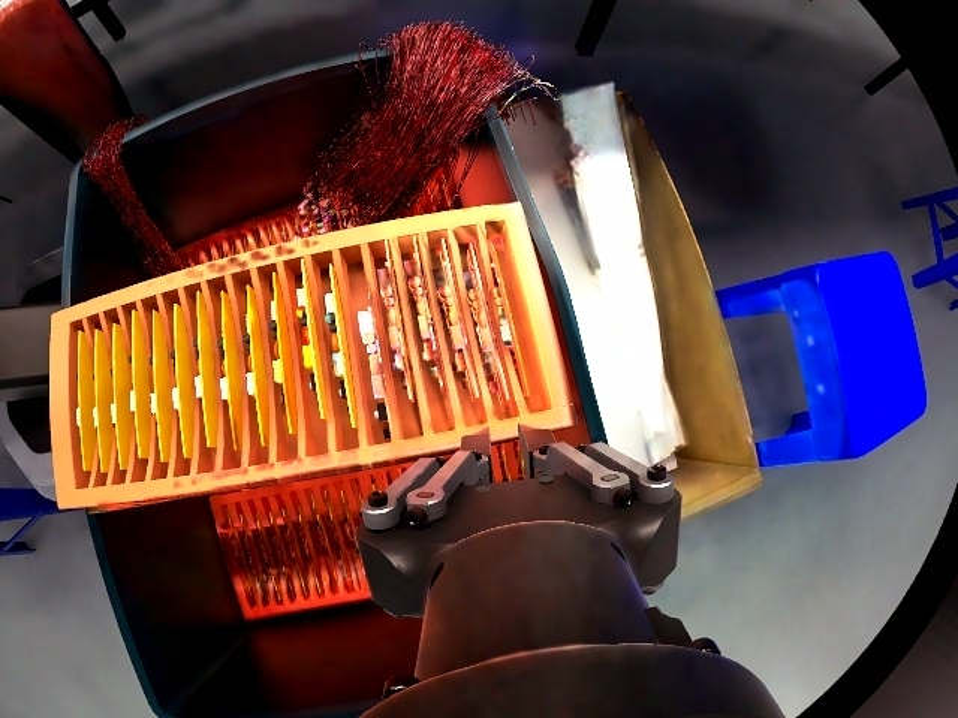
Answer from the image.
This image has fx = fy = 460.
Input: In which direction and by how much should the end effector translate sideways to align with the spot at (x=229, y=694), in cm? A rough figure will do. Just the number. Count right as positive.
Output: -23
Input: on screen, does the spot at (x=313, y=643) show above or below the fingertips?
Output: Below.
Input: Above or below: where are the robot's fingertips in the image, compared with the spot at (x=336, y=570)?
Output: Above.
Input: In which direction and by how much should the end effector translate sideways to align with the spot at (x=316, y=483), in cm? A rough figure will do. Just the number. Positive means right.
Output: -19
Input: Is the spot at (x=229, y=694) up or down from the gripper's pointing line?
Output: down
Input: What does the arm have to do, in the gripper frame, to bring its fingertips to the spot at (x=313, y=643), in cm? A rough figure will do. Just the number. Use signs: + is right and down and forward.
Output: (-18, 27, 10)
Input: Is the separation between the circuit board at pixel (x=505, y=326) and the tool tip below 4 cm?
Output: No.
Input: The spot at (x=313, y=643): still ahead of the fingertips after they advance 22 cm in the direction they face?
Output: No.
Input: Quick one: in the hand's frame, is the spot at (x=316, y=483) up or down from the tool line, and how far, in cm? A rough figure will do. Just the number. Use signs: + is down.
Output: 13
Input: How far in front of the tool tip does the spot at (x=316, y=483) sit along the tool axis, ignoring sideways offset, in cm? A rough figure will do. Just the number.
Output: 20
